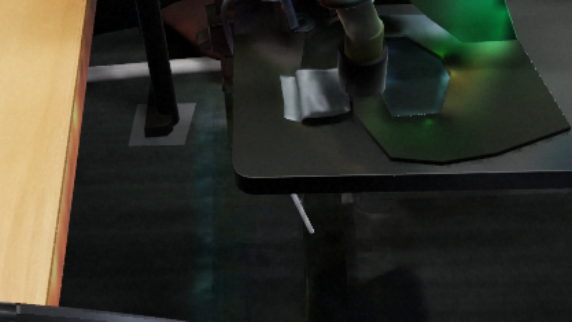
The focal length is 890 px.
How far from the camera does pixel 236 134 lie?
586mm

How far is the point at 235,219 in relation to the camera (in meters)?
1.556

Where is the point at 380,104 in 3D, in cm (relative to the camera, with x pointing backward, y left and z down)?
(-59.3, -6.1, -3.7)

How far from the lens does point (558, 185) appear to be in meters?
0.576

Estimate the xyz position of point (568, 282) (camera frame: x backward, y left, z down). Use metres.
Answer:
(-1.475, -0.443, 0.192)

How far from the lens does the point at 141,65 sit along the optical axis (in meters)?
1.745

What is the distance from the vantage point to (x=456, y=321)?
4.710 ft

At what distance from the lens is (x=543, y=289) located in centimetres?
146.8

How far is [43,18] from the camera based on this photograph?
63.4cm

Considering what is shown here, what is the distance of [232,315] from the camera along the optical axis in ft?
4.735

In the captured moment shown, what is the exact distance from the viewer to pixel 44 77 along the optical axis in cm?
59.8

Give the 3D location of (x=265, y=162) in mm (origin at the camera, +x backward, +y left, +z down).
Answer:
(-572, 14, 1)
